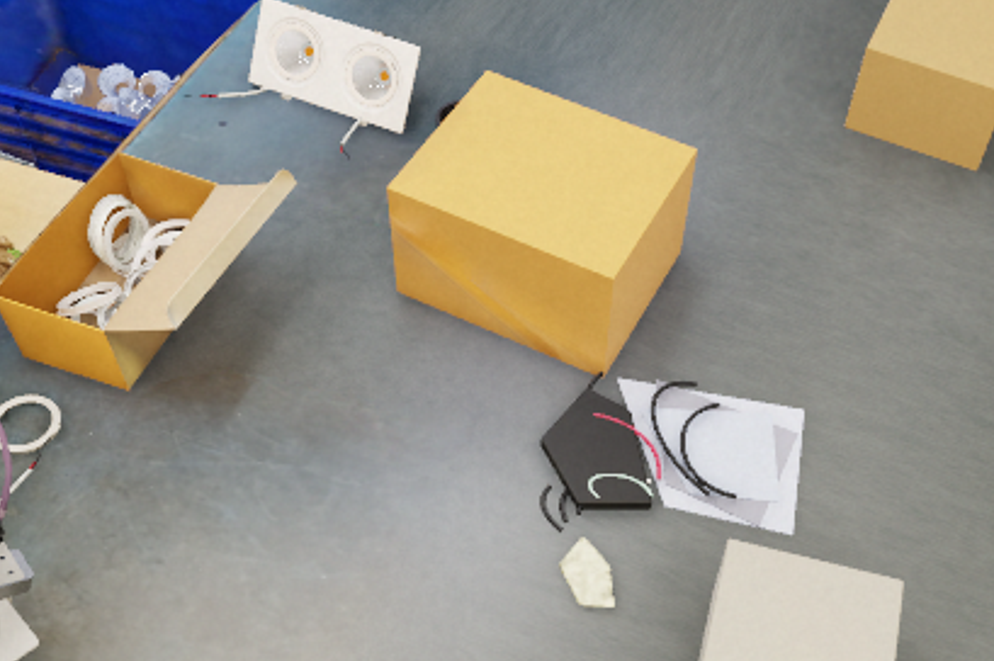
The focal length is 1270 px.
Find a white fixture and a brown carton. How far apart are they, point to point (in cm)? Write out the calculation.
White fixture: pixel (317, 59), depth ~ 194.6 cm
Brown carton: pixel (528, 168), depth ~ 163.6 cm
Gap across the image ~ 41.0 cm
Depth gap = 194.6 - 163.6 = 31.0 cm
Total distance = sqrt(gap across the image**2 + depth gap**2) = sqrt(41.0**2 + 31.0**2) = 51.4 cm
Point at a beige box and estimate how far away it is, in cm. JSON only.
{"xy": [839, 650], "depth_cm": 135.0}
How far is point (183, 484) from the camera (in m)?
1.551
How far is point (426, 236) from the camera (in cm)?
163.6
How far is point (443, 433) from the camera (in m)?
1.624
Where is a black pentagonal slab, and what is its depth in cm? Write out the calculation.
Pixel: (582, 450)
Edge pixels: (552, 464), (639, 444)
Span in the image = sqrt((639 - 552)**2 + (464 - 444)**2) = 89 px
Actual span ~ 11.4 cm
Distance = focal length * actual span / span in the image = 1270 * 11.4 / 89 = 162.7 cm
